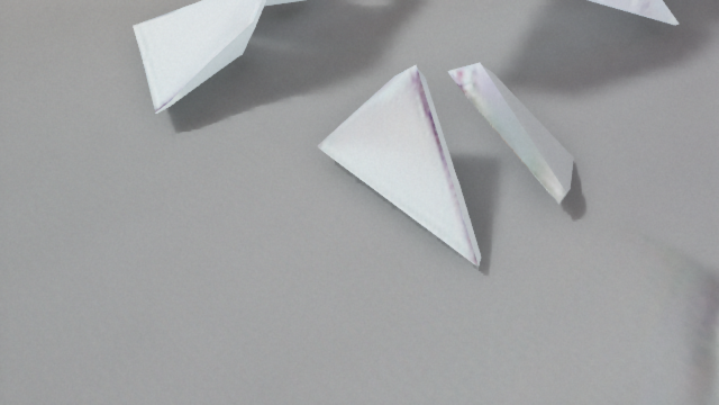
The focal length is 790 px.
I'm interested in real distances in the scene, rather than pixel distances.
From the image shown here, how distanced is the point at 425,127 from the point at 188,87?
0.231 ft

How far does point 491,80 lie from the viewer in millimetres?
188

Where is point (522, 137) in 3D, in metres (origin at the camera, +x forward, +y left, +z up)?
(0.184, -0.038, 0.015)

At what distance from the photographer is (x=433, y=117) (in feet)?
0.598

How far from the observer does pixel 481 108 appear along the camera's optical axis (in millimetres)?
187

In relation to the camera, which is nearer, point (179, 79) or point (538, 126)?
point (538, 126)

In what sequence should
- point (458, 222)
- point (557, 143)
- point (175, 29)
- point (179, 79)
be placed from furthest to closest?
point (175, 29), point (179, 79), point (557, 143), point (458, 222)

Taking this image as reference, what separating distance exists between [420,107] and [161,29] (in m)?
0.100

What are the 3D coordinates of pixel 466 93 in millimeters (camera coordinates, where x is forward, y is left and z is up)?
(188, -26, 26)

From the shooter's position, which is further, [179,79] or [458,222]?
[179,79]

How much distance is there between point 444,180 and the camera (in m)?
0.178

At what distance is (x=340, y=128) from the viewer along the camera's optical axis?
0.196m

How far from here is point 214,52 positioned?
0.709ft

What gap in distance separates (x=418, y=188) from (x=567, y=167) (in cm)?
3.7

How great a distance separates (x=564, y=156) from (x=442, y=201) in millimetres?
36

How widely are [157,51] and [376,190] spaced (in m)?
0.090

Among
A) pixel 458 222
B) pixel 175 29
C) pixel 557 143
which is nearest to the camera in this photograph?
pixel 458 222

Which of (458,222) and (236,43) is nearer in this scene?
(458,222)

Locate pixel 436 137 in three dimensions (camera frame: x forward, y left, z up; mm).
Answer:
(180, -18, 15)

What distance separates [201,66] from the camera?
0.215 metres

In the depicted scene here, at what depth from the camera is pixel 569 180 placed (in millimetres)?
184

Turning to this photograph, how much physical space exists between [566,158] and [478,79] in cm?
2.9

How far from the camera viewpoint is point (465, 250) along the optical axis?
0.172 metres
